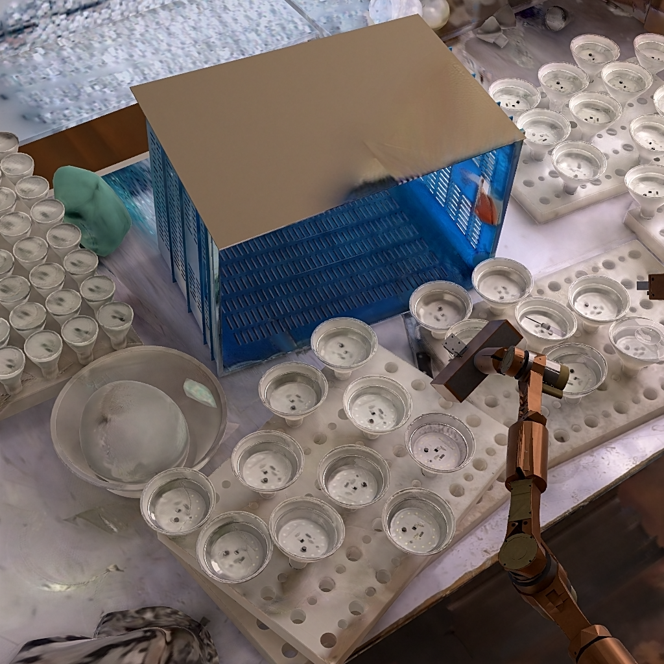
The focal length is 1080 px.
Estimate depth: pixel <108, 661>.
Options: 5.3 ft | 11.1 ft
5.3 ft
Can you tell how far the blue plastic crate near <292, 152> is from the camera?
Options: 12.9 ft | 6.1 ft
6.1 ft
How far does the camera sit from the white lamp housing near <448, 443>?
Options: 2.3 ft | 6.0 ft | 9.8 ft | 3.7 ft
6.0 ft
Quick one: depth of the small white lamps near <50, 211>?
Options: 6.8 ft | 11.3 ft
6.8 ft
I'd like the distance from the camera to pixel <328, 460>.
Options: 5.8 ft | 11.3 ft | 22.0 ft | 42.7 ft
5.8 ft
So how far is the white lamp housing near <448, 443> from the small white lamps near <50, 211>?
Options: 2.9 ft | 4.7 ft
2.9 ft
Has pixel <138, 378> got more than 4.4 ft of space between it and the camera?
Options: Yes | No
Yes
